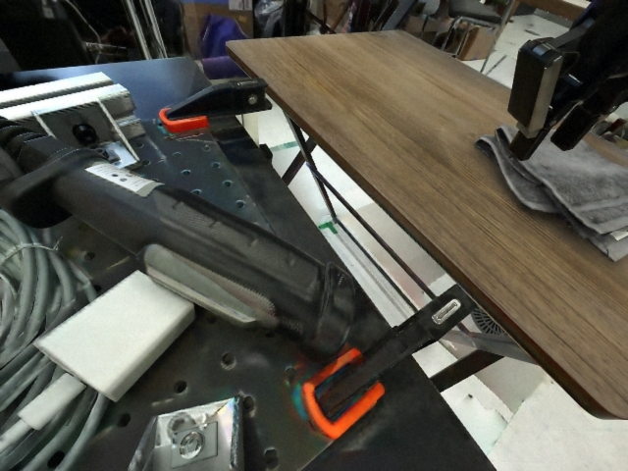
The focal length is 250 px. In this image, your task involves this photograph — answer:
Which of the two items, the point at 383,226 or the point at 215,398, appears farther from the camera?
the point at 383,226

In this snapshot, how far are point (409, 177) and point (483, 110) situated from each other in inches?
10.06

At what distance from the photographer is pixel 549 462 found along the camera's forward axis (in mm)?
744

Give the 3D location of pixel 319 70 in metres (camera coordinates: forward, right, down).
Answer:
(0.412, 0.009, -0.267)

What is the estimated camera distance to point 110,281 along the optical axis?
0.15 meters

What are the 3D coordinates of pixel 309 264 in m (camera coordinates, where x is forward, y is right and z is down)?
(0.136, -0.002, 0.015)

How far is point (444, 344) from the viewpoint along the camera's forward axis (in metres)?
0.90

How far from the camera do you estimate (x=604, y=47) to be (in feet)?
0.56

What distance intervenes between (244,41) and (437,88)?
13.35 inches

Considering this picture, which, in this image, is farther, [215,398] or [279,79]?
[279,79]

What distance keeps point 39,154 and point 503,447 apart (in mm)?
1147

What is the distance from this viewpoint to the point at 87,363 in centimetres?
10.2

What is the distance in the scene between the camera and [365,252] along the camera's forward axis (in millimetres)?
1010

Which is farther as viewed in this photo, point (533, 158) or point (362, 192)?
point (362, 192)

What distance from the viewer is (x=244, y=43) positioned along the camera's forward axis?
0.43 m

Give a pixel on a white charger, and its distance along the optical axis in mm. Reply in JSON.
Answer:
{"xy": [119, 356], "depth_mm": 106}

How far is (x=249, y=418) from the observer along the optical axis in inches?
4.98

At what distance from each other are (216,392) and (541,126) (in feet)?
0.98
